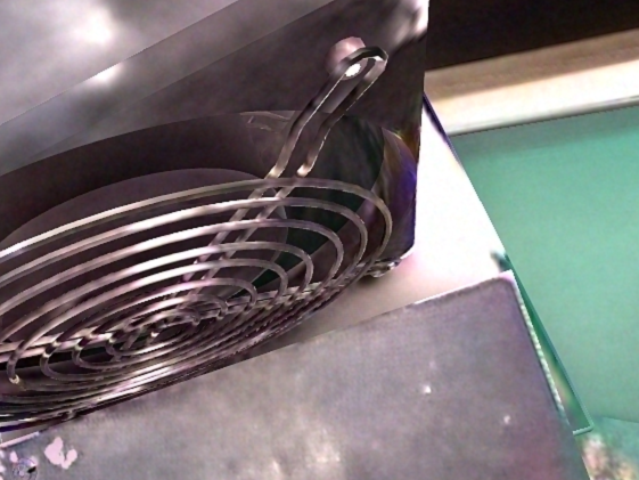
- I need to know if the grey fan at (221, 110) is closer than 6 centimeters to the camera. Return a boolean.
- false
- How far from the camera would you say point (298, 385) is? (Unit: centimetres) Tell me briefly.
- In camera coordinates, point (298, 385) has a depth of 22.0 centimeters.
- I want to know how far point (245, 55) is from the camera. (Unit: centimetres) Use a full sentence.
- The distance from the camera to point (245, 55) comes out to 9.4 centimeters.
